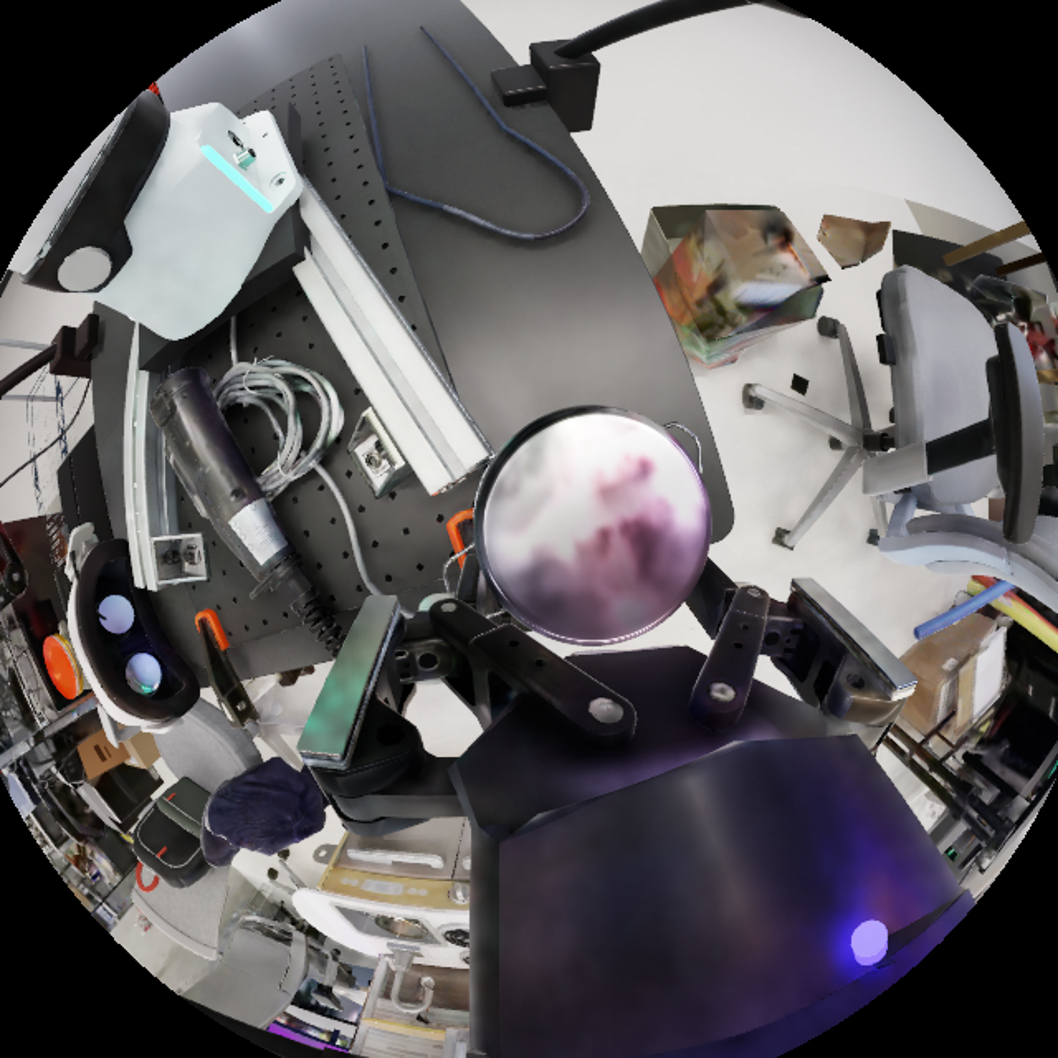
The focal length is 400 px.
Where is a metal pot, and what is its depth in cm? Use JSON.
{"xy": [567, 524], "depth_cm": 13.1}
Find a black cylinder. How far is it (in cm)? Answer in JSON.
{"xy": [215, 476], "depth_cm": 20.8}
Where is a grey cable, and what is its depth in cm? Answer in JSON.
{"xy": [324, 392], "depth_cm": 21.9}
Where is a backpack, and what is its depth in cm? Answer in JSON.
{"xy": [182, 819], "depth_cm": 53.6}
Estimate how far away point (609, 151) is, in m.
0.789
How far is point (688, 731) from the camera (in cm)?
6.9
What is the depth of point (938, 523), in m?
0.379
